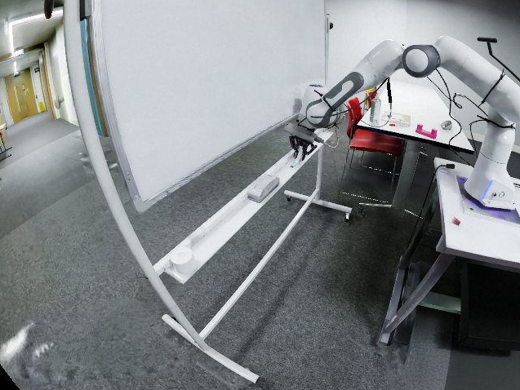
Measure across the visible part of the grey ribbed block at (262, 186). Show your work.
True span ≈ 12.9 cm
Edges: (249, 199), (273, 176)
Span in the image = √((273 − 249)² + (199 − 176)²) = 33 px
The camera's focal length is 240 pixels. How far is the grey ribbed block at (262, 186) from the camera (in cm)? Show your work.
Distance = focal length × true span ÷ span in the image = 240 × 12.9 ÷ 33 = 93.8 cm
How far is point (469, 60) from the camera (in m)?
0.50
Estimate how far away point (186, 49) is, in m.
0.48
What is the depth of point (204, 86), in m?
0.56
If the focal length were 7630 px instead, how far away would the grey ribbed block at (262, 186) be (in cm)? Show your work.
Distance = focal length × true span ÷ span in the image = 7630 × 12.9 ÷ 33 = 2982.6 cm
